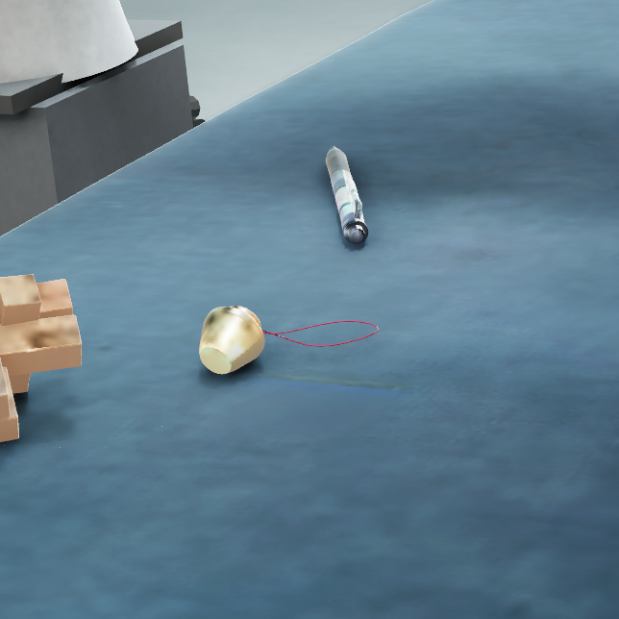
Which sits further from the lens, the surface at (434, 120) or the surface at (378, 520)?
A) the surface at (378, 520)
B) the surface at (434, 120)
B
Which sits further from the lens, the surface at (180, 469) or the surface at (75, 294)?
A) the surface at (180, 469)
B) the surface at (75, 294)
B
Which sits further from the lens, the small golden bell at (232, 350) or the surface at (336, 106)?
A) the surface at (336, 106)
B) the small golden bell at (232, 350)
A
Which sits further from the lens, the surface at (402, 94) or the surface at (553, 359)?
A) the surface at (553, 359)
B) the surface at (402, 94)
B
